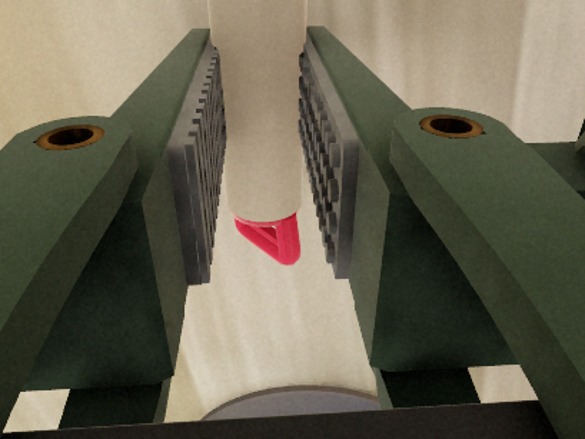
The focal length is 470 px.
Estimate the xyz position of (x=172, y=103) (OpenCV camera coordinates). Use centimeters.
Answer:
(-1.7, -1.6, 6.5)

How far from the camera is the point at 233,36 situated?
0.304ft

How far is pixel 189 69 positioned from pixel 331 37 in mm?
36

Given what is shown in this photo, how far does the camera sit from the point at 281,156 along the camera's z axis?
111 millimetres

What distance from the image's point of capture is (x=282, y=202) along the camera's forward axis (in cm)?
11.9

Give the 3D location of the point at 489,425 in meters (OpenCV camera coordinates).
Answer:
(0.010, 0.010, 0.025)

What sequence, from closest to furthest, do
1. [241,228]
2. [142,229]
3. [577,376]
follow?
[577,376] < [142,229] < [241,228]

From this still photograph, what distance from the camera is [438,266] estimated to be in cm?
4.8

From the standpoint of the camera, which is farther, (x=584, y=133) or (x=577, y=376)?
(x=584, y=133)

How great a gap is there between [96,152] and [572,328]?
3.7cm

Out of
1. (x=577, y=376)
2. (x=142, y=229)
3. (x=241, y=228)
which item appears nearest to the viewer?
(x=577, y=376)

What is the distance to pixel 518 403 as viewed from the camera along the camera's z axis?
0.083 feet

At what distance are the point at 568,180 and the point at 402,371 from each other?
0.028 m

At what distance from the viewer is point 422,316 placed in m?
0.052

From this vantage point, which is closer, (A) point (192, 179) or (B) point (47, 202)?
(B) point (47, 202)

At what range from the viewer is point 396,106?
2.50 inches

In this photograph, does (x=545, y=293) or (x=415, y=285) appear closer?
(x=545, y=293)

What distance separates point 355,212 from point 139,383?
33mm

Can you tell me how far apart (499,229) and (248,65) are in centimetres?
7.6

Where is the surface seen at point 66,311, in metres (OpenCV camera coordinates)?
(-0.023, 0.009, 0.048)

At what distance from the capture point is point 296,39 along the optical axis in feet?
0.316

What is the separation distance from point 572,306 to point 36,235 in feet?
0.103

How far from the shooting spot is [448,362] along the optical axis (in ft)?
0.184
